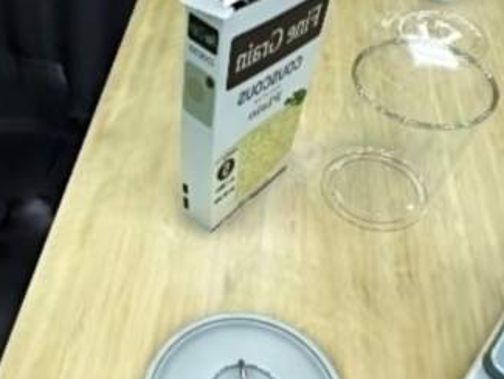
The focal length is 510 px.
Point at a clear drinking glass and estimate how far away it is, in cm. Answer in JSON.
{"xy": [393, 90], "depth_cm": 36.5}
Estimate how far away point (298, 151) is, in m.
0.417
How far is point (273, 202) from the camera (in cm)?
38.6
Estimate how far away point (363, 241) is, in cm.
36.6
